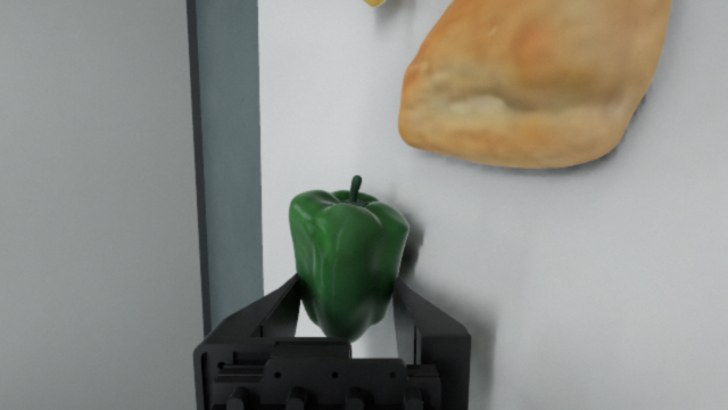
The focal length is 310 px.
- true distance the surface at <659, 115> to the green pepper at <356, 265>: 0.132 m
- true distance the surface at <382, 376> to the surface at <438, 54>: 0.135 m
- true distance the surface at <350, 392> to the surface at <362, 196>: 0.114 m
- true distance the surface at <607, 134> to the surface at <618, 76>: 0.019 m
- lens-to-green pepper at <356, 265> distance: 0.154 m
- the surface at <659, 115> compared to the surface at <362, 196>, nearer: The surface at <659, 115>
